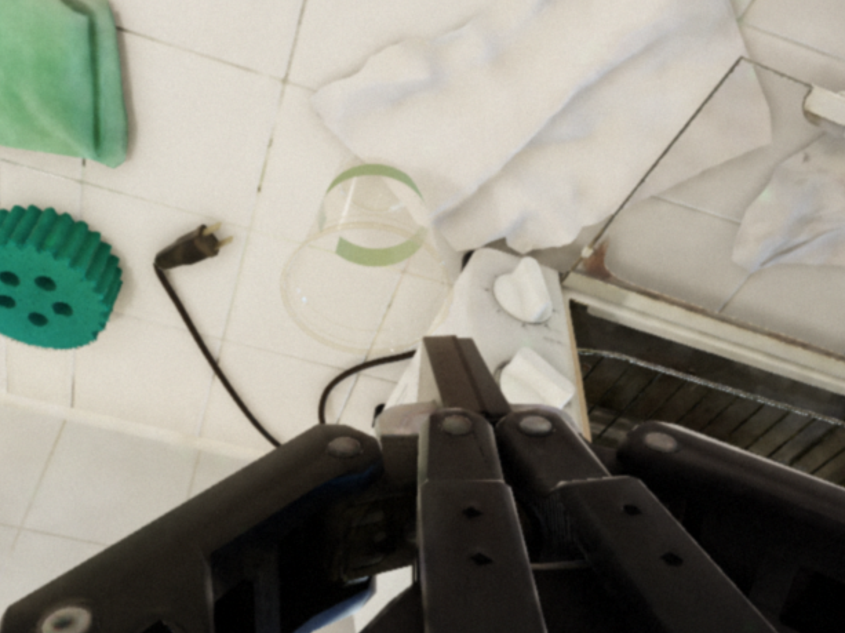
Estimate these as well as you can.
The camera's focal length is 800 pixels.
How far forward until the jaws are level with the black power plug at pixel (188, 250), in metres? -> Estimated 0.379 m.
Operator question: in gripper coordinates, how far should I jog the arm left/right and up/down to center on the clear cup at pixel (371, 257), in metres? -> The gripper should go 0.012 m to the right and 0.075 m down.
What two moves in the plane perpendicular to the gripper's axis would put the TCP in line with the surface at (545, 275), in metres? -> In the gripper's frame, pointing the fingers straight at the surface at (545, 275) calls for a shift of 0.124 m to the right and 0.090 m down.
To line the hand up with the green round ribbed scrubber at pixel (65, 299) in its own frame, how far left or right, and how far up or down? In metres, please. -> The in-plane displacement from the gripper axis to the green round ribbed scrubber at pixel (65, 299) amounts to 0.193 m to the left and 0.113 m down.
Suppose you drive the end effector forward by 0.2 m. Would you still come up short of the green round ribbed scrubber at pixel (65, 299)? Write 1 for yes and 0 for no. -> 1
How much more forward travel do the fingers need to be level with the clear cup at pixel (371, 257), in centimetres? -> 33.4 cm along the approach axis.
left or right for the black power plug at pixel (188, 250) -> Hmm, left.
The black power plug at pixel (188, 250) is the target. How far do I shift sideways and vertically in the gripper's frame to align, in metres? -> The sideways and vertical offset from the gripper's axis to the black power plug at pixel (188, 250) is 0.108 m to the left and 0.081 m down.
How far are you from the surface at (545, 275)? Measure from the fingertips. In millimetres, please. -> About 365 mm.
